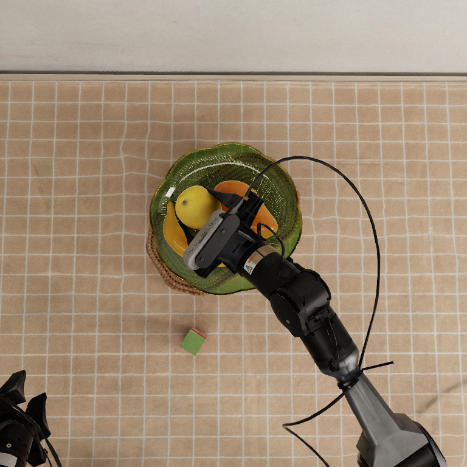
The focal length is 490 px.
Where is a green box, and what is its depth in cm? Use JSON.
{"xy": [192, 342], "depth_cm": 88.5}
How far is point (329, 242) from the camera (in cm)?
97.5
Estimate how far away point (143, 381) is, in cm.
94.2
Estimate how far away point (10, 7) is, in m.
0.787
